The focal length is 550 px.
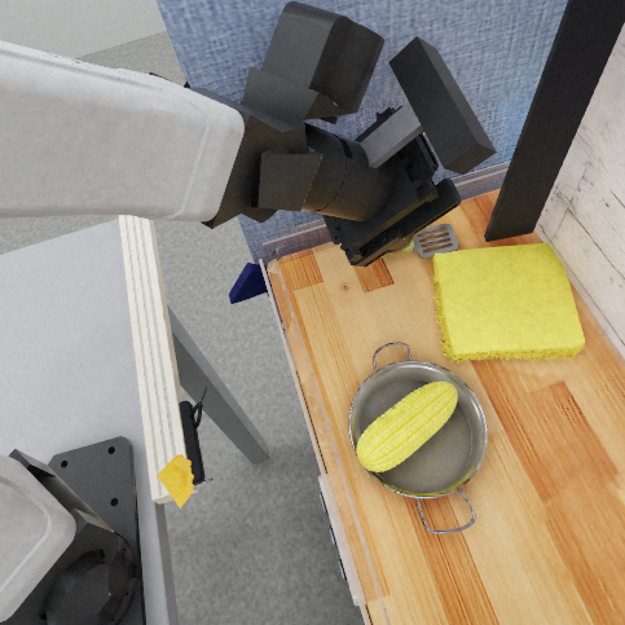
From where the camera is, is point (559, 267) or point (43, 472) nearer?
point (43, 472)

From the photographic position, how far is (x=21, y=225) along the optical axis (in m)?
1.779

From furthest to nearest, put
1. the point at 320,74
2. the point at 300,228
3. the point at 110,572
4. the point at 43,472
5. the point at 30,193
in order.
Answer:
the point at 300,228
the point at 110,572
the point at 43,472
the point at 320,74
the point at 30,193

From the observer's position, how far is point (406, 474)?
44.2 centimetres

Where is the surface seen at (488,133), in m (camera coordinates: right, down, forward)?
(0.168, -0.171, 0.514)

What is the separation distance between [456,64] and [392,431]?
290 millimetres

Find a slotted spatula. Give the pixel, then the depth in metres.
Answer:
(452, 234), 0.521 metres

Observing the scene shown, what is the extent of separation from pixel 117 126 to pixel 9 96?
1.69 inches

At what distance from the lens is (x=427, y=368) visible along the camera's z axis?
0.455 metres

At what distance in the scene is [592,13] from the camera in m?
0.293

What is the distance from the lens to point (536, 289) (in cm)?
48.9

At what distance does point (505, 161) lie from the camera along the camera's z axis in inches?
22.05

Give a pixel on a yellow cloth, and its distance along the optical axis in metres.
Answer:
(541, 306), 0.482 metres

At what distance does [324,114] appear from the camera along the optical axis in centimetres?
30.8

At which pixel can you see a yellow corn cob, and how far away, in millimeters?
[382,440], 407 millimeters

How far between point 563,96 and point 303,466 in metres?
1.133

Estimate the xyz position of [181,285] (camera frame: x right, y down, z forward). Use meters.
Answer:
(-0.388, -0.084, 1.608)

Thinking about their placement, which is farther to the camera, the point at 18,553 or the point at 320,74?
the point at 320,74

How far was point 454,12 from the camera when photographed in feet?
1.251

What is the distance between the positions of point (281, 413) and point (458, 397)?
989mm
